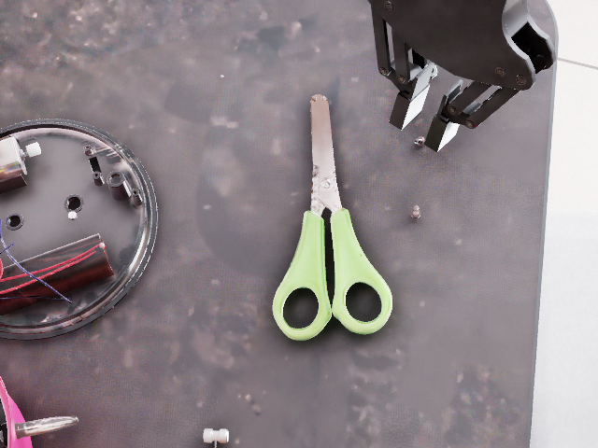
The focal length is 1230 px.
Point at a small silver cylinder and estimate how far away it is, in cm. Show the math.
Position in the image: (223, 433)
Endpoints: (203, 438), (228, 438)
Size in the image = 228 - 203 = 25 px
Physical size ≈ 1.2 cm
Distance = focal length · physical size / size in the image = 1230 · 1.2 / 25 = 59.0 cm
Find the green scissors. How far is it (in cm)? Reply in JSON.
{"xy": [310, 270], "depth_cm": 58.6}
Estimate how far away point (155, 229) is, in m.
0.605
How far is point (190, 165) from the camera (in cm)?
62.0
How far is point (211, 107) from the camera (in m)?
0.633
